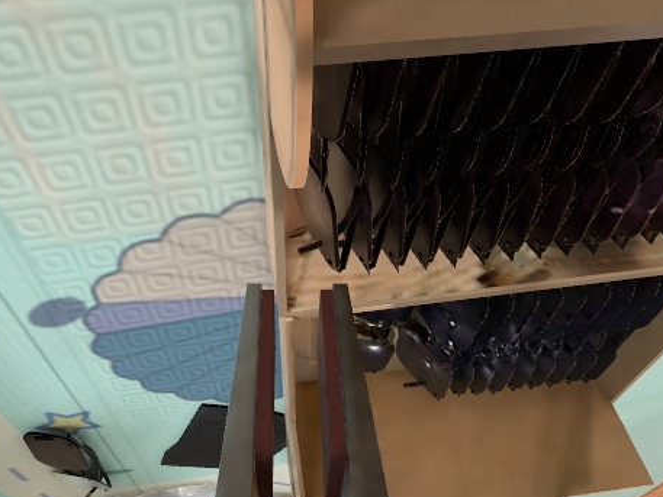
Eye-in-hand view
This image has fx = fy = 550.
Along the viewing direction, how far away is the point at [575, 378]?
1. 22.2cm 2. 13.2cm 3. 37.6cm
3

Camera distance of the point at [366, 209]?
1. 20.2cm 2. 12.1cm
1

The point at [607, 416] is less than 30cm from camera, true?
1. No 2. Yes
1

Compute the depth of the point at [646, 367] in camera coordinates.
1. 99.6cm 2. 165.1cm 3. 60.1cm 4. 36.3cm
4

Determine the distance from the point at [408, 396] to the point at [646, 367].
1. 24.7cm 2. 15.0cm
2

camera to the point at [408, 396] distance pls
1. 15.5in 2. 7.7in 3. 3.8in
1

